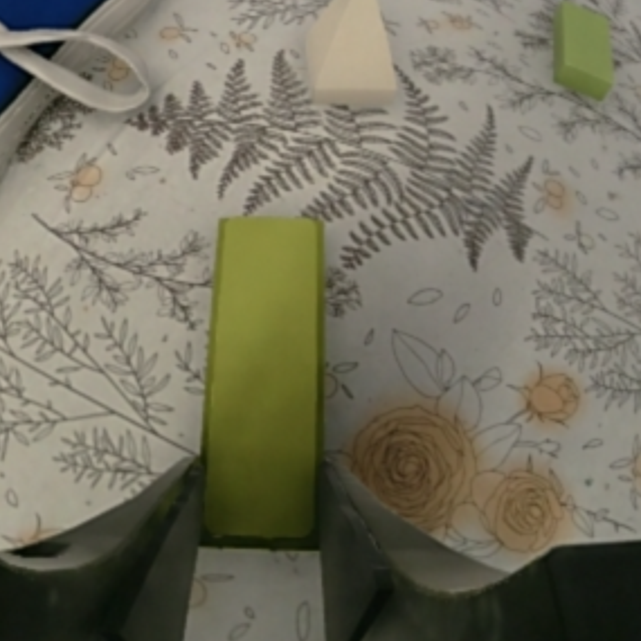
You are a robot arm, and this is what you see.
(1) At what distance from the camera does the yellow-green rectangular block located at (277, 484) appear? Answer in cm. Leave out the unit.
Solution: 13.5
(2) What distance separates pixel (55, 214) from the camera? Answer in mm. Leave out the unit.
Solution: 194
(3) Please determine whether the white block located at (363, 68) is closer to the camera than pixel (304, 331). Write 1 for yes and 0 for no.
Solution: 0
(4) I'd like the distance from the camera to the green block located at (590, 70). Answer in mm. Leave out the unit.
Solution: 223
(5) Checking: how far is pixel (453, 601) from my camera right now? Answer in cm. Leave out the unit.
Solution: 5.0
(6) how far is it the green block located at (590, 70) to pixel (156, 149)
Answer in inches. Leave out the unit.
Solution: 7.3
